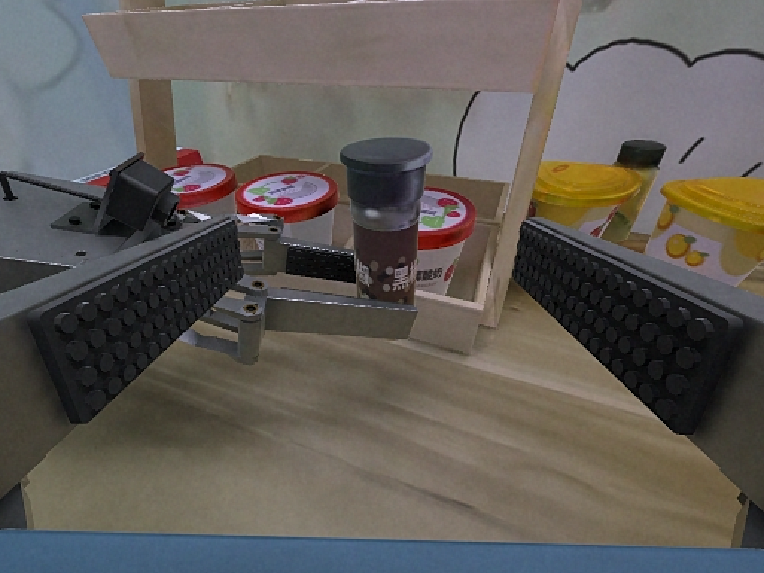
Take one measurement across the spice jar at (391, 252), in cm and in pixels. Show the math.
Physical size ≈ 3.3 cm
Edge pixels: (354, 252), (416, 252)
Apparent size = 416 − 354 = 62 px
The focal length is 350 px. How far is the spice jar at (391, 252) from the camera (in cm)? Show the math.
Distance from the camera = focal length × physical size ÷ apparent size = 350 × 3.3 ÷ 62 = 18.6 cm
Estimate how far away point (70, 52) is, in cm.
50.3
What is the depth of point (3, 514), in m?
0.044
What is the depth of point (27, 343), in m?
0.049
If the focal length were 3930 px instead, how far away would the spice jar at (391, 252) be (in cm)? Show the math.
Distance from the camera = focal length × physical size ÷ apparent size = 3930 × 3.3 ÷ 62 = 209.2 cm
